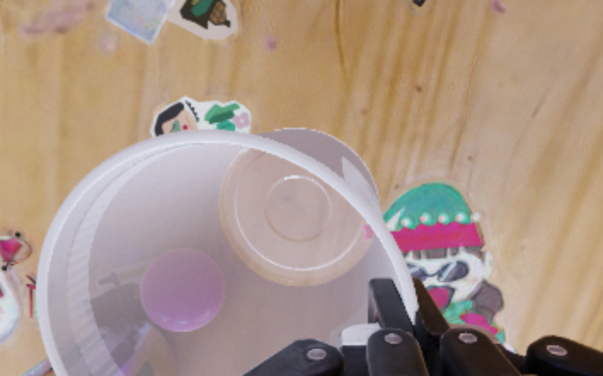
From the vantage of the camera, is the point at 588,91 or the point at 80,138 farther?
the point at 80,138

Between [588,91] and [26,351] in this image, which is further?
[26,351]

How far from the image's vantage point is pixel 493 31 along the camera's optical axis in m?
0.287

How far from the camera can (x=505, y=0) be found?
0.283m

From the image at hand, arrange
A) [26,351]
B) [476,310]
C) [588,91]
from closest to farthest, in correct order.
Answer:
[588,91], [476,310], [26,351]

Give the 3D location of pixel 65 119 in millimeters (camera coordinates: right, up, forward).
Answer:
(-144, 41, 334)

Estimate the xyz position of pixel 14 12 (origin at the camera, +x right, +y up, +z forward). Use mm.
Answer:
(-167, 102, 323)

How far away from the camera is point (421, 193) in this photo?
1.024 feet

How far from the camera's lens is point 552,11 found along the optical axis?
0.921 feet

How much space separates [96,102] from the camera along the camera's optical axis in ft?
1.077

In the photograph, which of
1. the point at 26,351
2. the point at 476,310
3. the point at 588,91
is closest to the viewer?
the point at 588,91

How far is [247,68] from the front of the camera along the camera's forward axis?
1.019 ft

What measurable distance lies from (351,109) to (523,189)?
4.23 inches

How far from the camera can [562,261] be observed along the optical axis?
30.9cm

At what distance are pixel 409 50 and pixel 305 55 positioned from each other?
5.7cm

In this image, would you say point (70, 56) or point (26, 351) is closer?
point (70, 56)

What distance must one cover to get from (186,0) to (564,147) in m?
0.224

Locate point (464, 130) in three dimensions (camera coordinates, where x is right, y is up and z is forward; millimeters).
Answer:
(91, 32, 301)

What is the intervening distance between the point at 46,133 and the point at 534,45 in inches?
11.31

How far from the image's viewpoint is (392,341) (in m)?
0.122

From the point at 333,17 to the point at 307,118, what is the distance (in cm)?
5.6

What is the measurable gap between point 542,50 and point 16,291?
36.1cm

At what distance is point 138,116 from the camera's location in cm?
32.6
